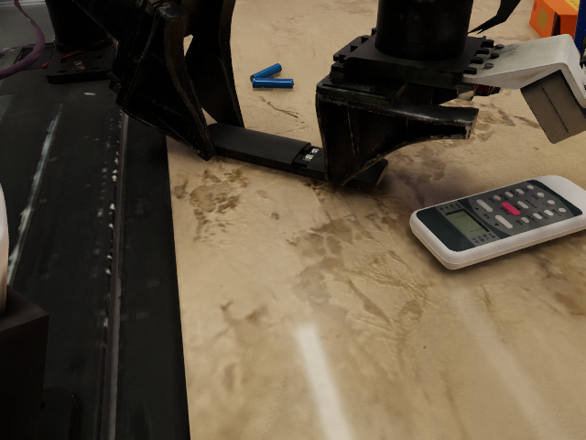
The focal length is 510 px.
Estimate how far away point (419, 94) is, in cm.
37.6
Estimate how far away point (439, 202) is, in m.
0.38
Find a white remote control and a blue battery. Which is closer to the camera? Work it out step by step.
White remote control: pixel (487, 236), depth ≈ 31.7 cm
Blue battery: pixel (290, 83), depth ≈ 54.1 cm
Depths: 31.7 < 54.1
Answer: white remote control
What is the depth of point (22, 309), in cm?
10.9
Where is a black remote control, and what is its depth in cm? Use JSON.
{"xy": [266, 150], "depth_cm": 41.6}
